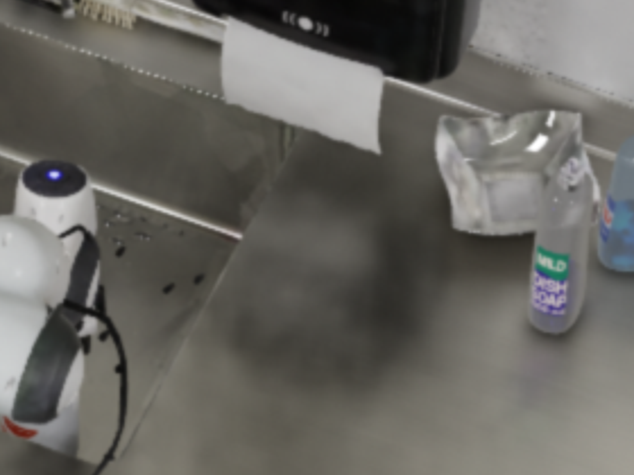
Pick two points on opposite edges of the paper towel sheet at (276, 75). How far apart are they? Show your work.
Real span ≈ 19.1 cm
Edges: (221, 57), (377, 110)
Span in pixels = √((377 − 221)² + (110 − 57)²) = 165 px
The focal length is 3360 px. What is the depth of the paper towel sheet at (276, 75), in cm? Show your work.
Depth = focal length × real span / span in pixels = 3360 × 19.1 / 165 = 388.9 cm
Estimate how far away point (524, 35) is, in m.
3.993
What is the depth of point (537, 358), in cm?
390.0
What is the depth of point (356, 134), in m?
3.920
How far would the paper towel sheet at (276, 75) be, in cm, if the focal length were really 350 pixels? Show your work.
Depth = focal length × real span / span in pixels = 350 × 19.1 / 165 = 40.5 cm
